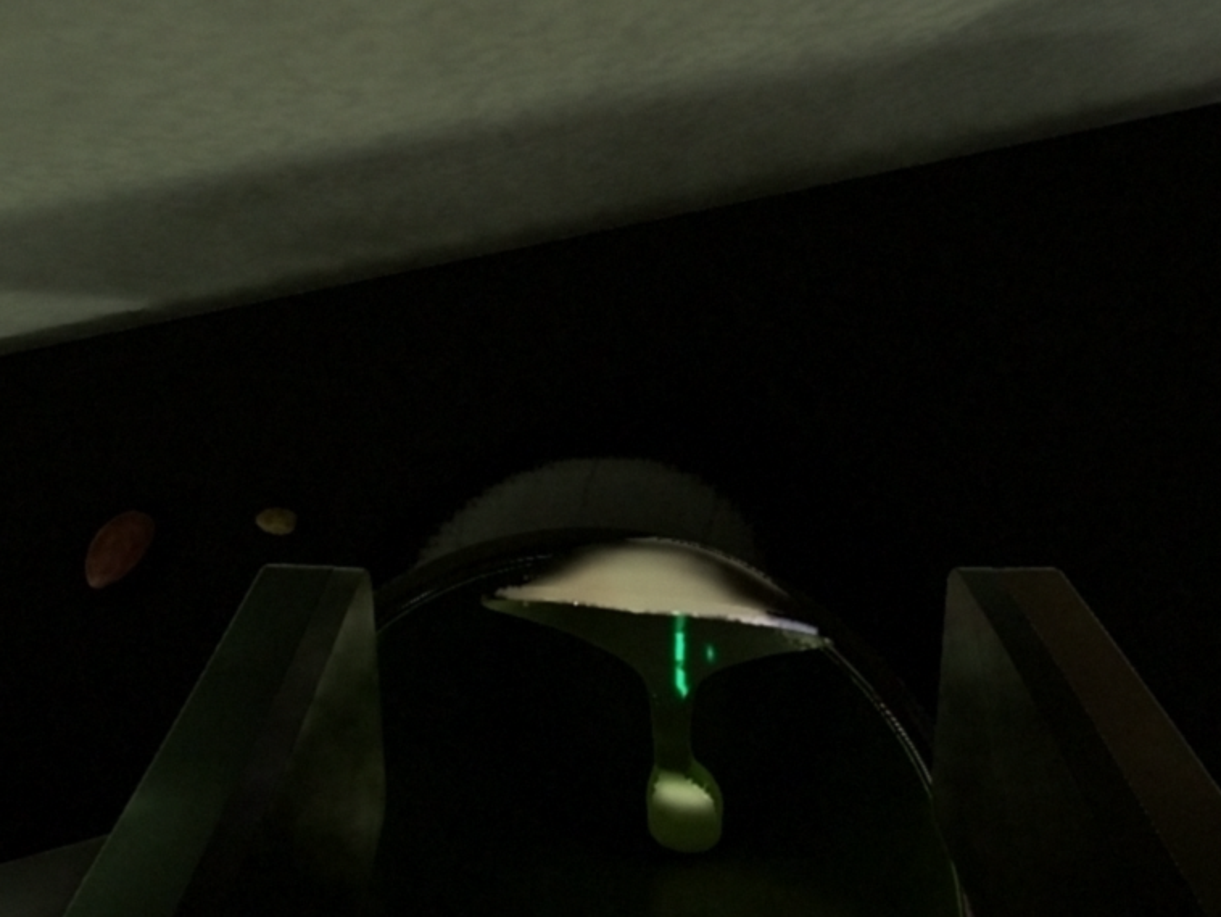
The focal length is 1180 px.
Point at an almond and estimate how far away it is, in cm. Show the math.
Pixel: (134, 526)
Edge pixels: (87, 578), (149, 515)
Size in the image = √((149 - 87)² + (578 - 515)²) = 88 px
True size ≈ 1.8 cm
Distance = focal length × true size / size in the image = 1180 × 1.8 / 88 = 24.1 cm
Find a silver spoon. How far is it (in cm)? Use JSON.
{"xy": [614, 595], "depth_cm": 8.8}
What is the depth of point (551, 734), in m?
0.23
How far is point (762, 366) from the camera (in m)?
0.24
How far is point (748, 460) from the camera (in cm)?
17.1
